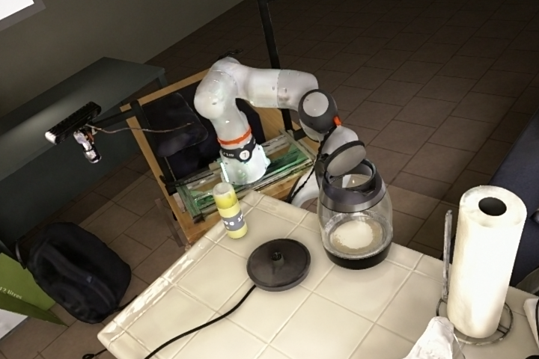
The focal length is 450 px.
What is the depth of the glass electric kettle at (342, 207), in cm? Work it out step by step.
Physical size ~ 15.2 cm
Opposite edges: (316, 212), (390, 199)
Apparent size = sqrt((390 - 316)**2 + (212 - 199)**2) = 75 px
Depth = focal length * physical size / apparent size = 450 * 15.2 / 75 = 91.2 cm
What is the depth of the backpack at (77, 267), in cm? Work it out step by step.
Physical size ~ 37.3 cm
Opposite edges: (50, 297), (101, 241)
Apparent size = sqrt((101 - 50)**2 + (297 - 241)**2) = 76 px
Depth = focal length * physical size / apparent size = 450 * 37.3 / 76 = 220.9 cm
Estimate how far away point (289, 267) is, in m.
1.012
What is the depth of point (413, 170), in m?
2.554
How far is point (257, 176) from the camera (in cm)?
154.7
